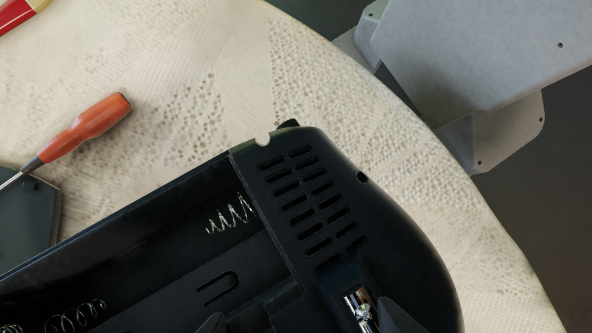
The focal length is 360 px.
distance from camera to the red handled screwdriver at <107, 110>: 0.303 m
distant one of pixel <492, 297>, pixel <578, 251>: Pixel <578, 251>
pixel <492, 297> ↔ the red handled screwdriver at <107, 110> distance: 0.368 m
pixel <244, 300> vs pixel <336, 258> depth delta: 0.027 m
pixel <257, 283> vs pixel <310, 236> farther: Pixel <257, 283>
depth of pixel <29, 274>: 0.138 m
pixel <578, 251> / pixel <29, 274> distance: 1.448 m
